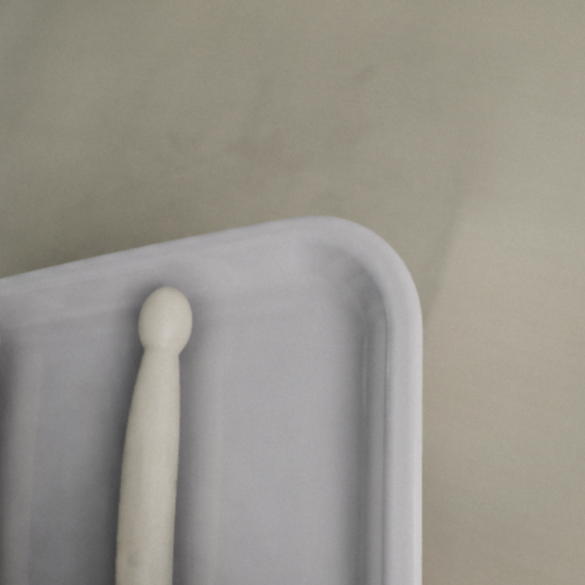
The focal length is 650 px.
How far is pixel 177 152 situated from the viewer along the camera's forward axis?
0.391 meters

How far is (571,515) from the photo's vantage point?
8.69 inches

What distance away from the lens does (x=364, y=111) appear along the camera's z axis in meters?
0.335

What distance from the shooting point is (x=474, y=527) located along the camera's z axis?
9.33 inches

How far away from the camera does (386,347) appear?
0.140 m

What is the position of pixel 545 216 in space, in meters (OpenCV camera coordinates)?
(0.109, -0.034, 0.268)

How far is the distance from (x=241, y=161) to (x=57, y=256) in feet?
0.472

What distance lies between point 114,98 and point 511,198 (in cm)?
29.9

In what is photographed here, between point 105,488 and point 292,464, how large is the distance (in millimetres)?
60

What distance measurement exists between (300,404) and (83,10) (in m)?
0.501

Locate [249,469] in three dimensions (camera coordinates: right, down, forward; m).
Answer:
(-0.011, 0.043, 0.156)

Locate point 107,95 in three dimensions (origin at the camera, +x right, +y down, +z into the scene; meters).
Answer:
(-0.138, -0.141, 0.453)

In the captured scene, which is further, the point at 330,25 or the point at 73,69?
the point at 73,69

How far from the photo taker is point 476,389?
0.256m

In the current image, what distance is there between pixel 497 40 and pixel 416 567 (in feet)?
0.925

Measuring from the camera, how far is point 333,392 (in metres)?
0.153

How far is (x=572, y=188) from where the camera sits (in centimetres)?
26.6

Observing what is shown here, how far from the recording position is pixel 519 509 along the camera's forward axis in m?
0.231

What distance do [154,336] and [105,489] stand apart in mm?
48
